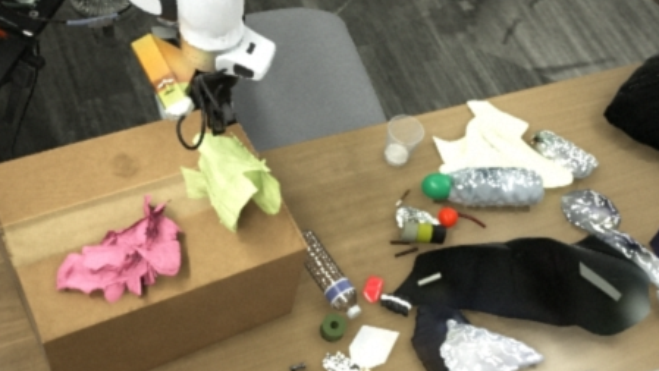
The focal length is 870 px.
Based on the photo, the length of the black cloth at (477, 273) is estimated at fifty-three centimetres.
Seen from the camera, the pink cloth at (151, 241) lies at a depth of one hundred forty-four centimetres.
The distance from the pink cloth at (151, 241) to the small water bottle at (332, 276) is forty-four centimetres.
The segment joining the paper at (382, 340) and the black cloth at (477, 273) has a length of twenty-six centimetres.
